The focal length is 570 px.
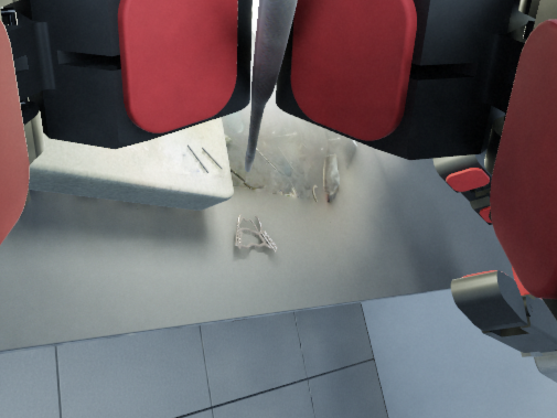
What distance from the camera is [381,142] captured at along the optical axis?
4.81 inches

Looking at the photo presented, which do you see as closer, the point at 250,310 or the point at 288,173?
the point at 250,310

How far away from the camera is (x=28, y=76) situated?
10.8cm

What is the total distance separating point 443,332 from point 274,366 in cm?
60.4

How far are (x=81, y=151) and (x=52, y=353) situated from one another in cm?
86.3

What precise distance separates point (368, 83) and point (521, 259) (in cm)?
4.9

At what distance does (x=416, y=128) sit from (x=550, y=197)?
0.148 feet

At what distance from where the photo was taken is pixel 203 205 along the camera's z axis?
0.495m

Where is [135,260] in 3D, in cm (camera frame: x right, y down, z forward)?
(-11.3, 4.0, 44.7)

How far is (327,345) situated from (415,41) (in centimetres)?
180.5

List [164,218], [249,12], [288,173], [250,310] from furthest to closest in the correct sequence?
[288,173]
[250,310]
[164,218]
[249,12]

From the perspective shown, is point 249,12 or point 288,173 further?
point 288,173

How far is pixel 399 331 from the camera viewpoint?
1.994 m

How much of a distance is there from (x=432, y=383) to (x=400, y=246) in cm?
124.3

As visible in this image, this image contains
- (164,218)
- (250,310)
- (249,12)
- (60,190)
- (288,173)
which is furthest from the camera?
(288,173)

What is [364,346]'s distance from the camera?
6.628 feet

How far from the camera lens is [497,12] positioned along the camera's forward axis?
0.108 metres

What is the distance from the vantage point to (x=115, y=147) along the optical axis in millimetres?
117

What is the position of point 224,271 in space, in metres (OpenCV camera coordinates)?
(-0.050, 0.056, 0.525)

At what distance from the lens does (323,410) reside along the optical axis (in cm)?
174.6

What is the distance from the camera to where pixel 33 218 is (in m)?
0.387

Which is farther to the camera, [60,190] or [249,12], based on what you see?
[60,190]

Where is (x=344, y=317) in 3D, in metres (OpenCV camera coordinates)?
(0.216, 0.354, 1.976)
